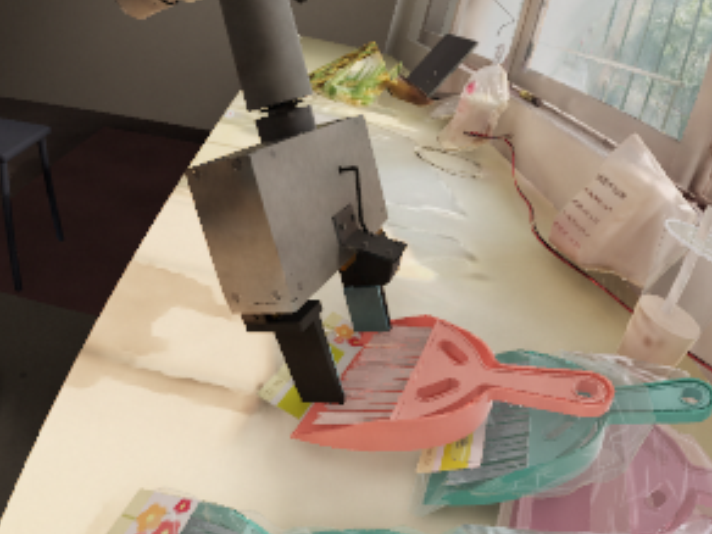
<question>Depth estimate for the whitish bag at (603, 230), please.</question>
<answer>about 56.9 centimeters</answer>
<question>Depth estimate for the milk tea cup at (686, 301), please.</question>
<answer>about 33.9 centimeters</answer>
<question>Depth estimate for the coral red brush at (369, 376), please.</question>
<answer>about 32.7 centimeters</answer>
<question>Depth estimate for the coral red dustpan at (452, 425), please.</question>
<answer>about 27.7 centimeters</answer>
<question>Depth estimate for the black rectangular panel at (454, 47), please.</question>
<answer>about 126.0 centimeters</answer>
<question>Depth estimate for the spot at (301, 271), please.</question>
<answer>about 25.5 centimeters</answer>
<question>Give the 3D distance separating the spot at (340, 420) and the milk tea cup at (686, 301).</question>
<answer>about 28.7 centimeters</answer>
